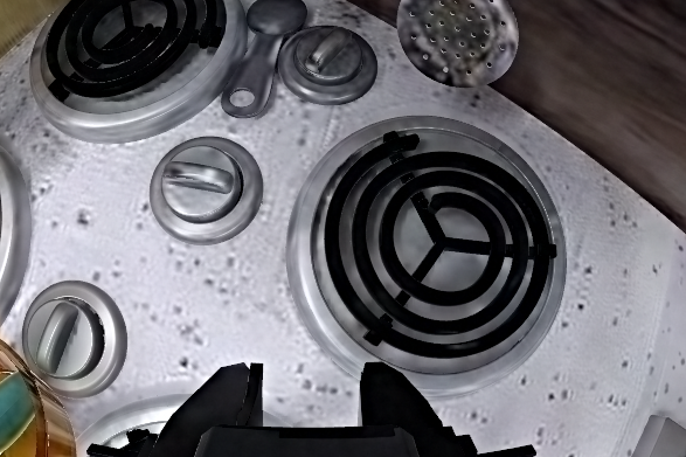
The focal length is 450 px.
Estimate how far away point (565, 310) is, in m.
0.19
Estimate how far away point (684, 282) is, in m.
0.19
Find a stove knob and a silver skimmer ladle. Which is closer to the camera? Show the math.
Stove knob: pixel (339, 53), depth ≈ 23.1 cm
Silver skimmer ladle: pixel (493, 48), depth ≈ 15.3 cm
Compare the depths: 15.3 < 23.1
Answer: silver skimmer ladle
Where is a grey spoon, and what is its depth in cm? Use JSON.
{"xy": [256, 64], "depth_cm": 23.4}
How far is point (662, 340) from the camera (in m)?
0.18
